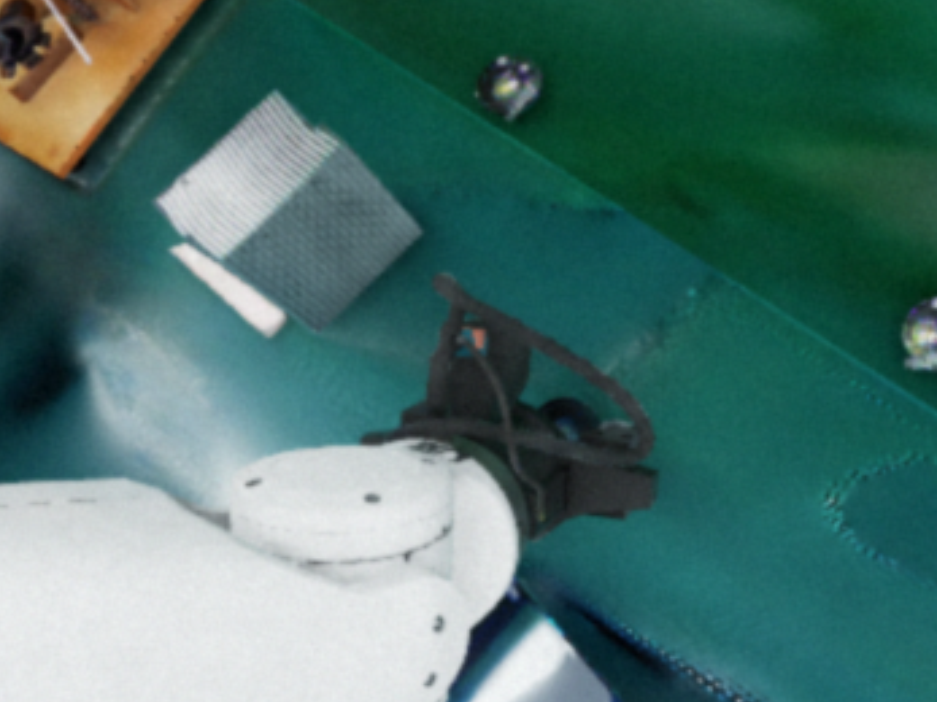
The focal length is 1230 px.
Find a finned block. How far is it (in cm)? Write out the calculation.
Pixel: (309, 206)
Edges: (230, 272), (353, 149)
Size in the image = √((353 - 230)² + (272 - 149)²) = 174 px
Actual size ≈ 9.3 cm
Distance from the camera = focal length × actual size / size in the image = 1230 × 9.3 / 174 = 65.7 cm
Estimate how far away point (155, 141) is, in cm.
83.4
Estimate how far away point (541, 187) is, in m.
0.76
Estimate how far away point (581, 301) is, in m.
0.73
